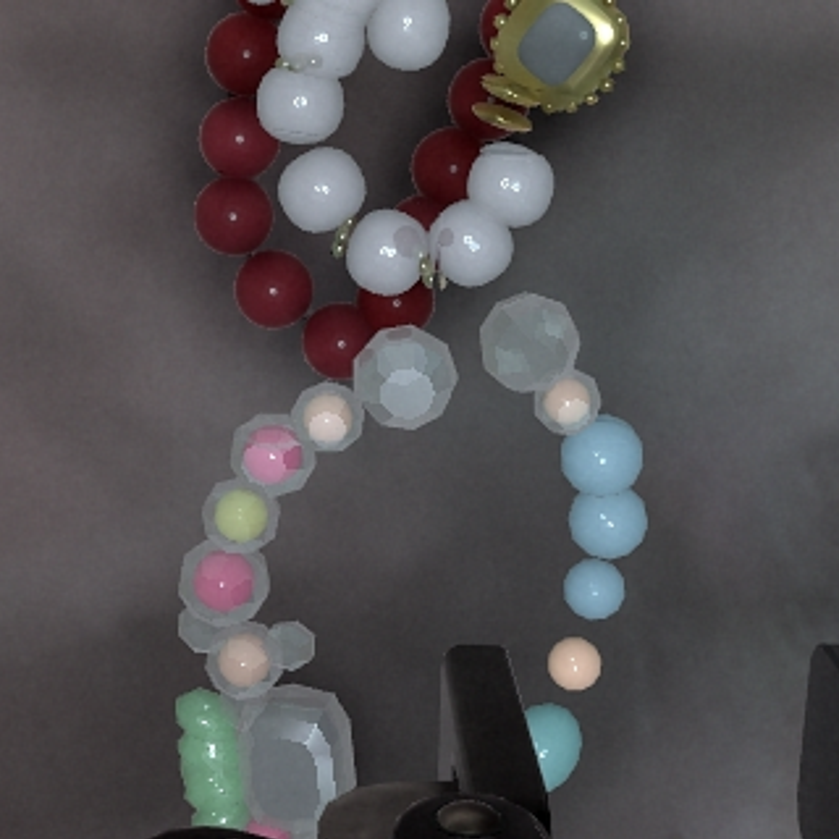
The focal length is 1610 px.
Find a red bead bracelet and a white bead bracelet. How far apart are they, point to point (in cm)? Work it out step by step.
Red bead bracelet: pixel (253, 32), depth ~ 19.4 cm
White bead bracelet: pixel (465, 226), depth ~ 19.1 cm
Difference across the image ~ 3.5 cm
Depth difference = 19.4 - 19.1 = 0.3 cm
Total distance = sqrt(difference across the image**2 + depth difference**2) = sqrt(3.5**2 + 0.3**2) = 3.5 cm
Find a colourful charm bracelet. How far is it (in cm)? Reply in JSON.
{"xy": [260, 766], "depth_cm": 21.9}
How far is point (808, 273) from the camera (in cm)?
21.1
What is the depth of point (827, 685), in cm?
15.9
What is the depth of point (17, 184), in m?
0.207
